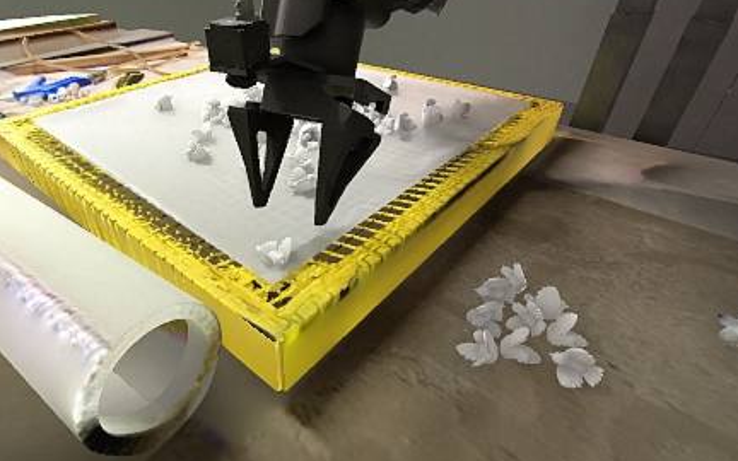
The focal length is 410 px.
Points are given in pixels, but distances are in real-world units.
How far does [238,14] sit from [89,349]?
0.616ft

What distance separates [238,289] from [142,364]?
0.316 ft

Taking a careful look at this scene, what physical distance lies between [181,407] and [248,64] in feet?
0.72

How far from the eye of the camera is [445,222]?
435mm

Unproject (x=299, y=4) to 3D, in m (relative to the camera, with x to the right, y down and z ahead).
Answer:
(-0.045, -0.142, 0.256)

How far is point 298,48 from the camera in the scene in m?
0.27

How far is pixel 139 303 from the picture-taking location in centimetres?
20.6

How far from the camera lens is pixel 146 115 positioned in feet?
1.94

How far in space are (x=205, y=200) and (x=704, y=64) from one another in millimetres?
719

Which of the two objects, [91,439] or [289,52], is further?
[289,52]

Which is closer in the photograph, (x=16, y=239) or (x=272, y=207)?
(x=16, y=239)

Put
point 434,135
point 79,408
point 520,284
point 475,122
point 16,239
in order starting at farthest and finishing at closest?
point 475,122
point 434,135
point 520,284
point 16,239
point 79,408

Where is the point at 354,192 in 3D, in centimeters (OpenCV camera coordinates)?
(-1.9, -4.1, 43.7)

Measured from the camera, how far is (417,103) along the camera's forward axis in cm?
68.4

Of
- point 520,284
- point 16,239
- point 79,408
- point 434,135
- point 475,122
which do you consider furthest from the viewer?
point 475,122

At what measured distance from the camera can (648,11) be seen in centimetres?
68.5

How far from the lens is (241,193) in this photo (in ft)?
1.38

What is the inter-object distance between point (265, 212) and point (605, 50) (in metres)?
0.63

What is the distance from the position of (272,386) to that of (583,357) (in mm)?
222

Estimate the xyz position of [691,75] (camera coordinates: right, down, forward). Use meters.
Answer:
(0.454, -0.224, 0.689)

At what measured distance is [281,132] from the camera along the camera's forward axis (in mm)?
326

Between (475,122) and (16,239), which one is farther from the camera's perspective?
(475,122)

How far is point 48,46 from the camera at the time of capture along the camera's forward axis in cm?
94.7
